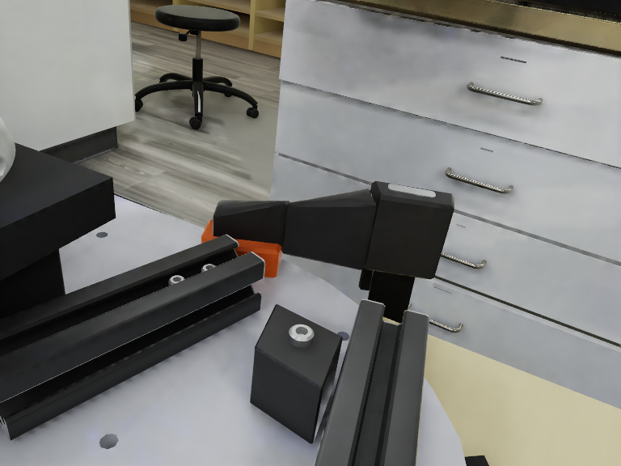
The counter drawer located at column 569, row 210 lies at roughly 80.1 cm from the camera.
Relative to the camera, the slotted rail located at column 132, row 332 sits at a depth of 16.7 cm.
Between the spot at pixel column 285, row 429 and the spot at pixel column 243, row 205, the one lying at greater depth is the spot at pixel column 243, row 205.
